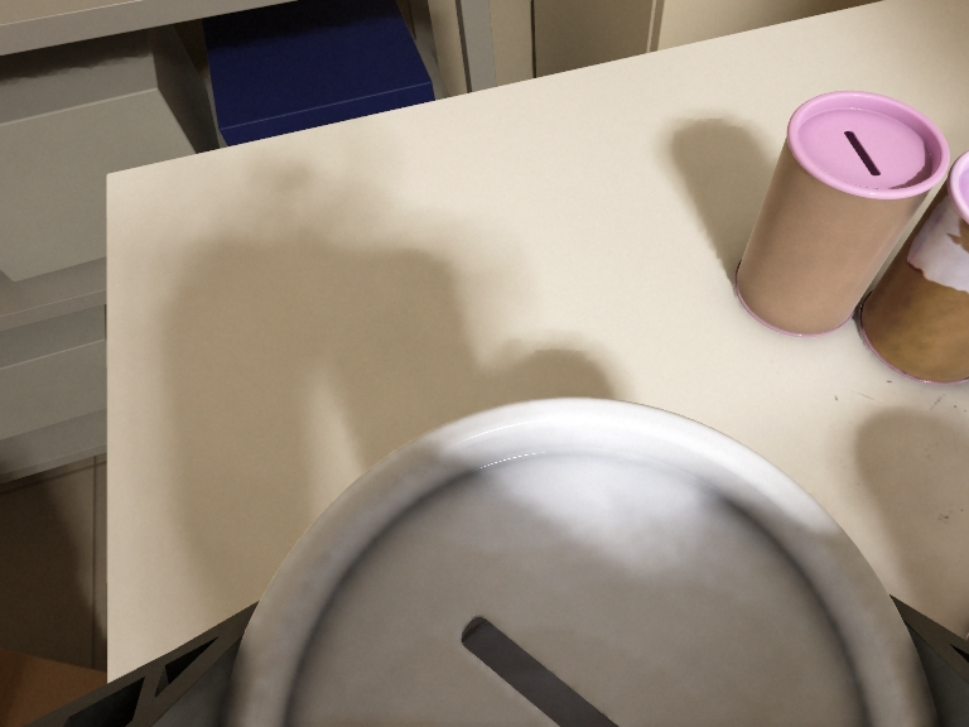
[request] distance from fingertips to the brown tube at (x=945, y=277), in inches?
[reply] The brown tube at (x=945, y=277) is 11.6 inches away.
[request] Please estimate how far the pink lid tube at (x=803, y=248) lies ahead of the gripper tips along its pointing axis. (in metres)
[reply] Roughly 0.256 metres ahead of the tips.
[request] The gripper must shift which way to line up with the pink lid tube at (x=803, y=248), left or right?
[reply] It's right for the pink lid tube at (x=803, y=248).
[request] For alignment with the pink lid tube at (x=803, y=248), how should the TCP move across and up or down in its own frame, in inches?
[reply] Shift 4.6 inches to the right and 0.6 inches up.
